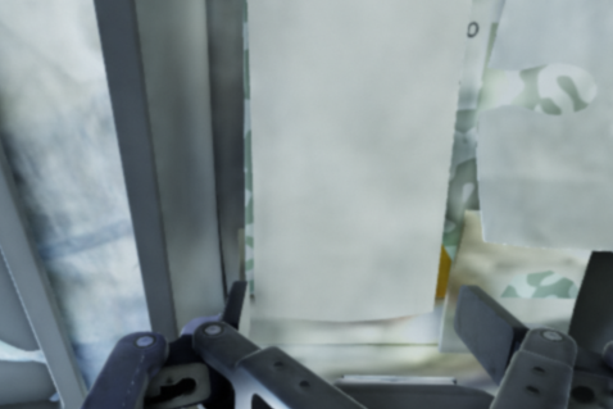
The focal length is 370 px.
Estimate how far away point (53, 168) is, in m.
0.21
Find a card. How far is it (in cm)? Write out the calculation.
Position in the image: (367, 208)
Endpoints: (251, 128), (454, 128)
Size in pixels = 454 − 251 = 203 px
True size ≈ 8.3 cm
Depth = focal length × true size ÷ size in pixels = 370 × 8.3 ÷ 203 = 15.1 cm
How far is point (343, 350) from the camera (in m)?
0.20
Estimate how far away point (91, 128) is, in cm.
20.5
